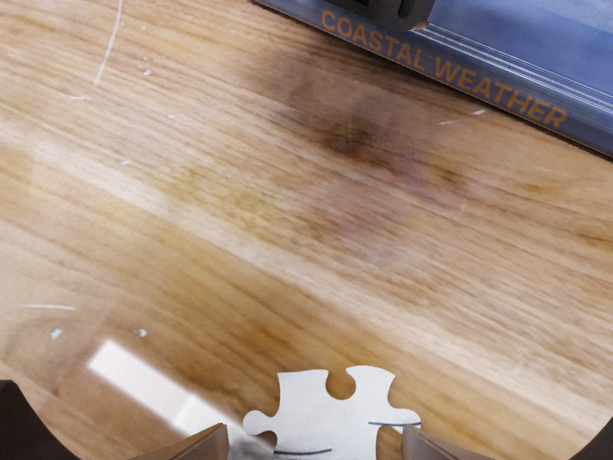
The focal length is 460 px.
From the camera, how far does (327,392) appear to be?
0.528 feet

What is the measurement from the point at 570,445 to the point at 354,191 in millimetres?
121

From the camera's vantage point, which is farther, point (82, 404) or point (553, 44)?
point (553, 44)

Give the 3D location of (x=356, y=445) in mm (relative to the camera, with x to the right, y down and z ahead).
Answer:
(17, 72, 153)

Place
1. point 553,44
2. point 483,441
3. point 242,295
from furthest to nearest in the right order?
point 553,44
point 242,295
point 483,441

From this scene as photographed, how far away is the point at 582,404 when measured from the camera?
0.158 meters

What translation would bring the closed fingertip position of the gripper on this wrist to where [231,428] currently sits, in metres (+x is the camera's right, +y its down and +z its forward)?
(-0.029, 0.001, 0.007)

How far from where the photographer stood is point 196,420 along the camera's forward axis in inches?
6.31

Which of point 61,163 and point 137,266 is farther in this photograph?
point 61,163

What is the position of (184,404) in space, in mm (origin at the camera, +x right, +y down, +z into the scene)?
(-44, 62, 163)

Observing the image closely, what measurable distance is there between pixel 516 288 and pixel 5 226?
0.704 feet

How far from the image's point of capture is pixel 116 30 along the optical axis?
0.825 ft

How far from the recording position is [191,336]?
0.570ft

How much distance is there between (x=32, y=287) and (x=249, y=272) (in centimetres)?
8.8

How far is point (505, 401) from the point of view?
160 millimetres

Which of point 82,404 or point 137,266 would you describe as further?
point 137,266

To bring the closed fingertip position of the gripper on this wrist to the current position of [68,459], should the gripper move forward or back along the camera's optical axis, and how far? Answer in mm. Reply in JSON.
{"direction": "back", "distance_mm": 92}

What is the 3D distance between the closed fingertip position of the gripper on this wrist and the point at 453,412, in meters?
0.049

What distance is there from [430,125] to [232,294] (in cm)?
12.0

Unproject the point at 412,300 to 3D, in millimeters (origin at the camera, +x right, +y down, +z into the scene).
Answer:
(41, 27, 177)

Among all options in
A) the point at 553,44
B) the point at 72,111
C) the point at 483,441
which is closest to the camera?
the point at 483,441

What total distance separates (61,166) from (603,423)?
241 millimetres

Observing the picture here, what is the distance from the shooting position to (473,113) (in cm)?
21.7

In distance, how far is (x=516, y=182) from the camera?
0.653ft

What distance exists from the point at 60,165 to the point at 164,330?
3.84 inches

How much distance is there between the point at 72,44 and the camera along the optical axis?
0.248 m

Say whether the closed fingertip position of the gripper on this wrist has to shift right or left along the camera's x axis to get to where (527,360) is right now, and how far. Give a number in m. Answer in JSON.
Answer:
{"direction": "right", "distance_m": 0.077}
